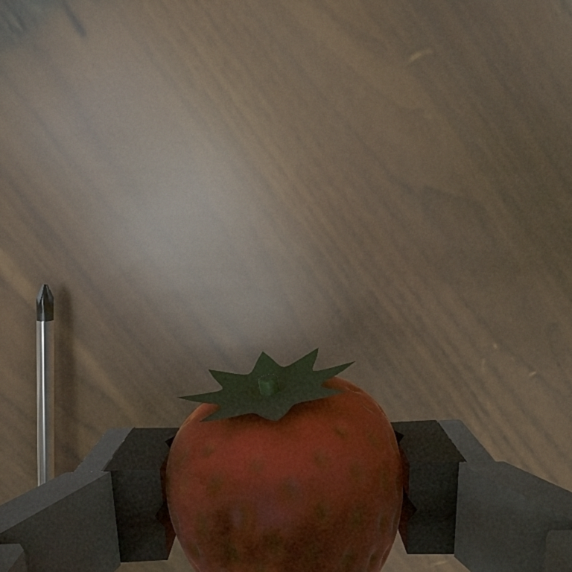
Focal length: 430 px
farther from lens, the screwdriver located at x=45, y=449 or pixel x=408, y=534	The screwdriver located at x=45, y=449
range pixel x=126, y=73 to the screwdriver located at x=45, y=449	151 mm
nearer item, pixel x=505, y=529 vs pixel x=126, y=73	Pixel x=505, y=529
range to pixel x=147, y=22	158 mm
